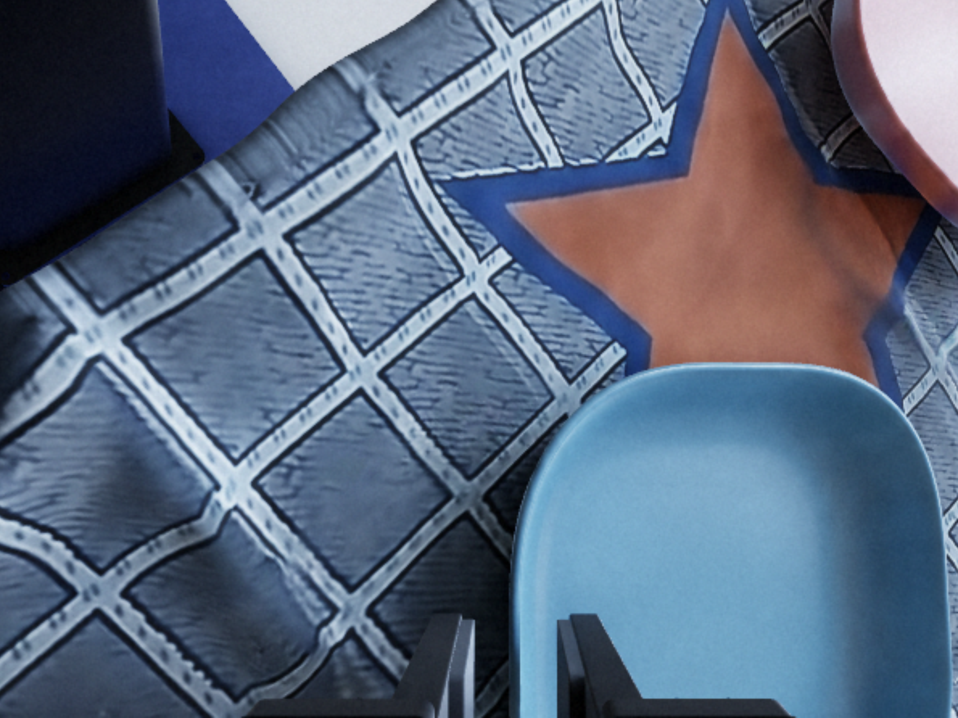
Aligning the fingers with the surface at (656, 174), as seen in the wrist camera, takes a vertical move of 13.3 cm up.
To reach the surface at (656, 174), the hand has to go right.
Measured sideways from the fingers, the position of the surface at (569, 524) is 1.5 cm to the right.
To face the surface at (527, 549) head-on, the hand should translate 0.3 cm to the right and 2.5 cm up.
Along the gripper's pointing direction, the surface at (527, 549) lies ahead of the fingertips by 2.2 cm.
